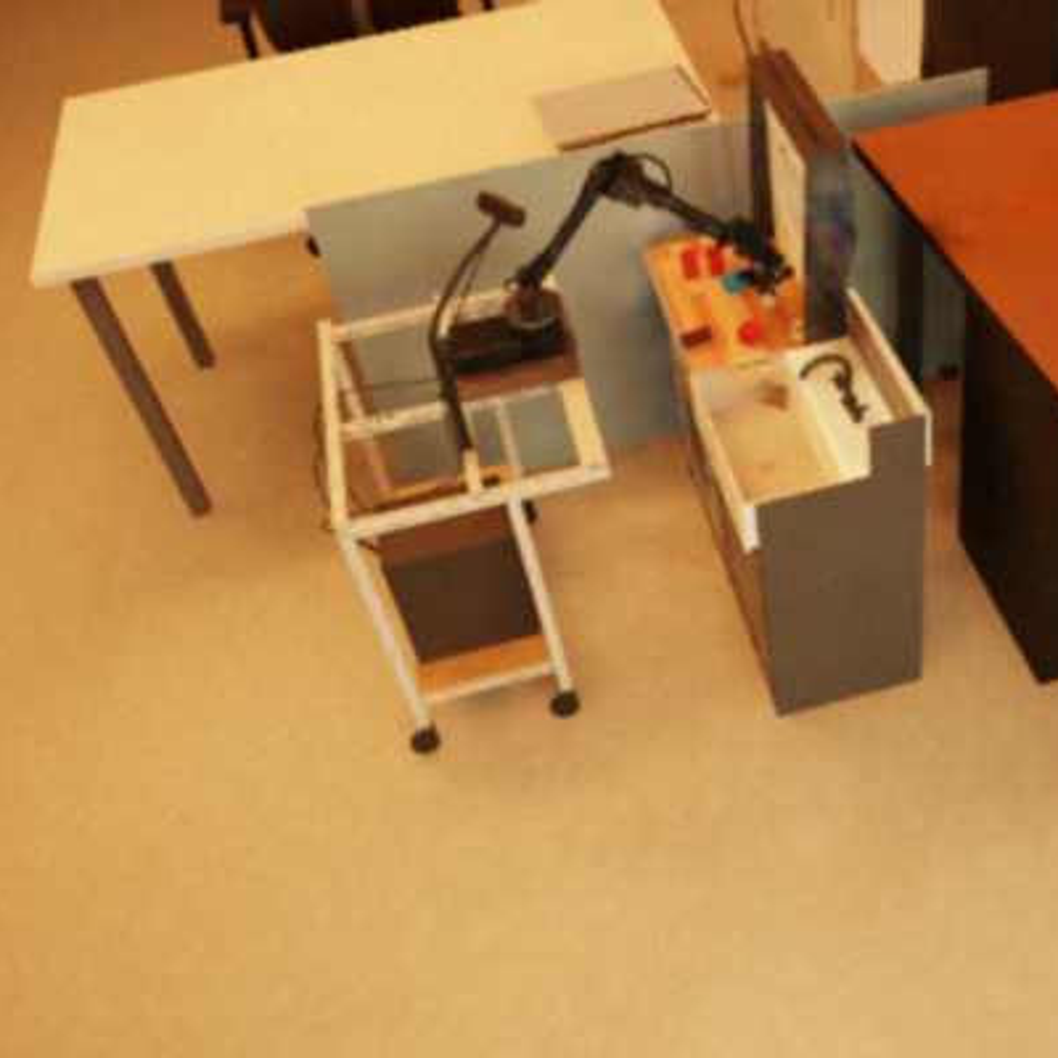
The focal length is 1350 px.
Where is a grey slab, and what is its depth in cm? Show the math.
Position in the image: (572, 115)
Endpoints: (544, 125), (697, 91)
Size in pixels = √((697 - 544)² + (125 - 91)²) = 157 px
Actual size ≈ 30.5 cm
Depth = focal length · actual size / size in pixels = 1350 · 30.5 / 157 = 262.3 cm
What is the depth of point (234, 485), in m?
3.035
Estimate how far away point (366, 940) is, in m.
2.210
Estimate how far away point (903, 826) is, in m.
2.260
